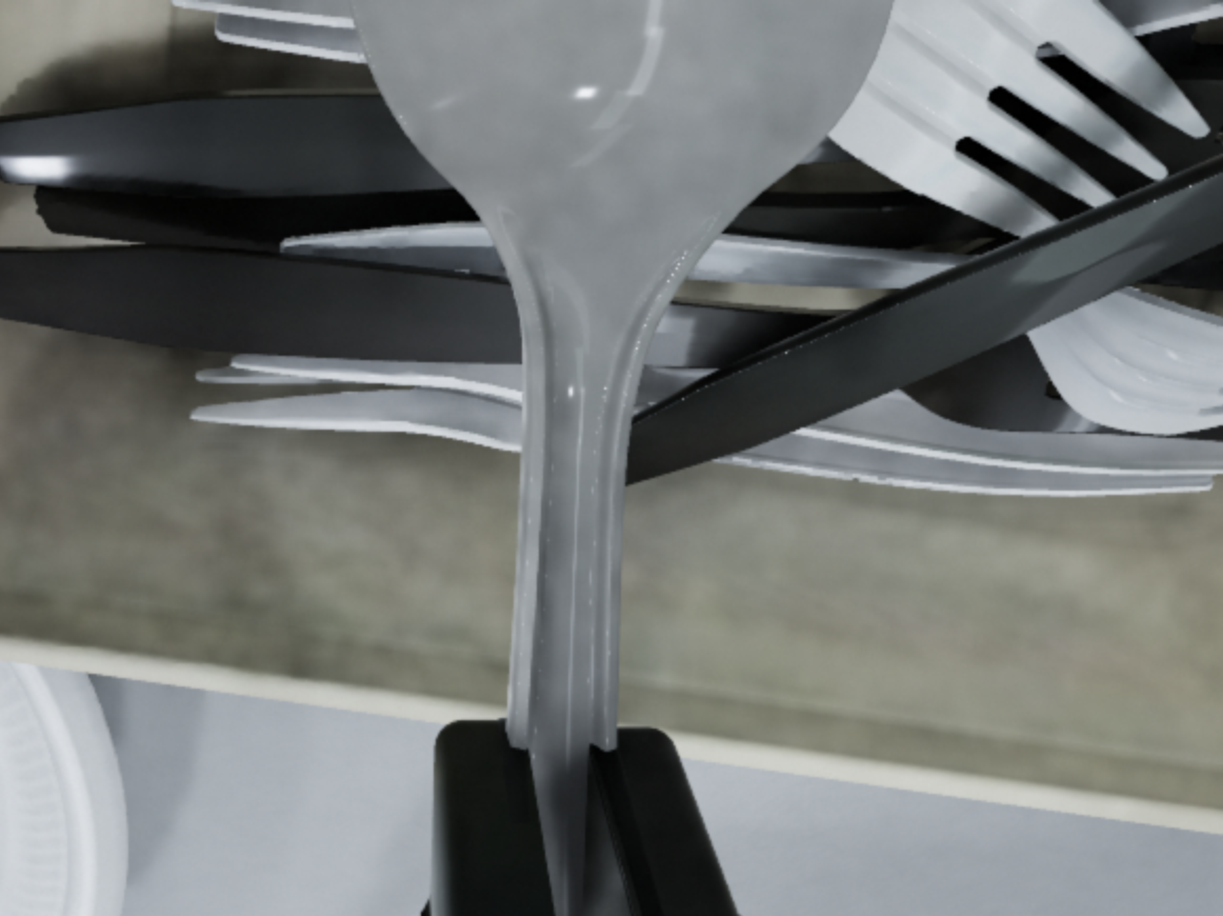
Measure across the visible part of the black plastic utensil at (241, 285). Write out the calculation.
Physical size: about 1.3 cm
Edges: (236, 353), (244, 248)
Size in pixels = sqrt((244 - 236)^2 + (353 - 248)^2) = 105 px
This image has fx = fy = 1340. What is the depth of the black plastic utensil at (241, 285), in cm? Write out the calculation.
Distance = focal length * physical size / size in pixels = 1340 * 1.3 / 105 = 16.6 cm
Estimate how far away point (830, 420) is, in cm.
18.8
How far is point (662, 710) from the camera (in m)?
0.17
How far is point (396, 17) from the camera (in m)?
0.07
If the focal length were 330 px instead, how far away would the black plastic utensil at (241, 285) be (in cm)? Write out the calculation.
Distance = focal length * physical size / size in pixels = 330 * 1.3 / 105 = 4.1 cm
